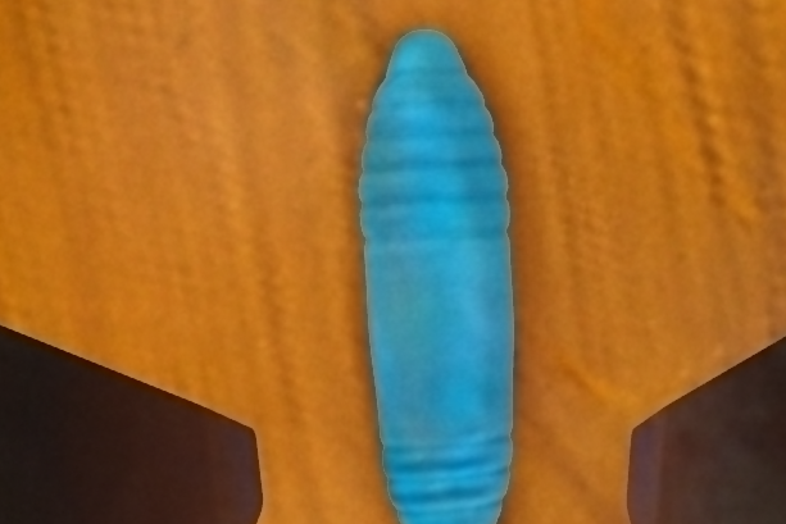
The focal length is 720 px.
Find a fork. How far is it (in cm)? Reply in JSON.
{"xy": [441, 176], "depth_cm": 10.6}
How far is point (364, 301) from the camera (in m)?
0.124
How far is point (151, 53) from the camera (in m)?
0.122
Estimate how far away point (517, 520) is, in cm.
12.6
